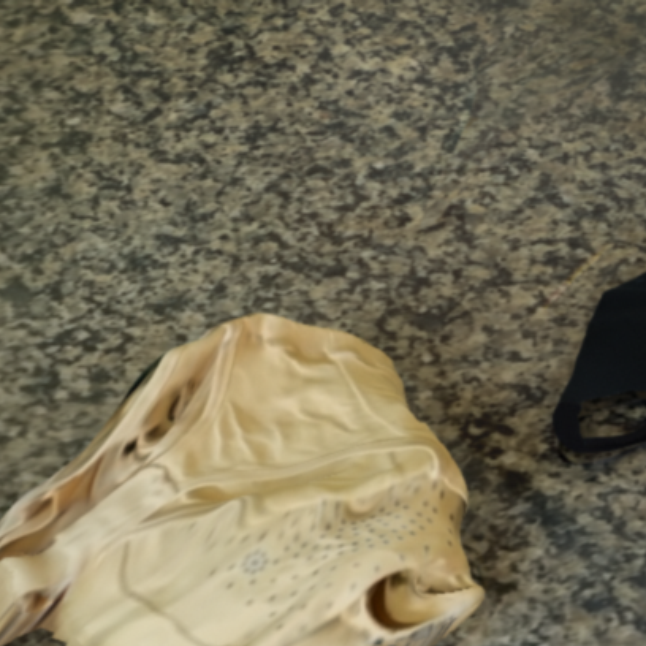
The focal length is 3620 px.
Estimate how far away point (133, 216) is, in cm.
219.8
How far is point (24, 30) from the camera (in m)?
2.42
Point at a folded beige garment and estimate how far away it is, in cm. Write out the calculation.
Position in the image: (330, 543)
Opposite edges: (66, 644), (425, 423)
Apparent span = √((425 - 66)² + (644 - 423)²) = 422 px
Real span ≈ 21.7 cm
Depth = focal length × real span / apparent span = 3620 × 21.7 / 422 = 186.1 cm
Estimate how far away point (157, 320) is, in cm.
209.7
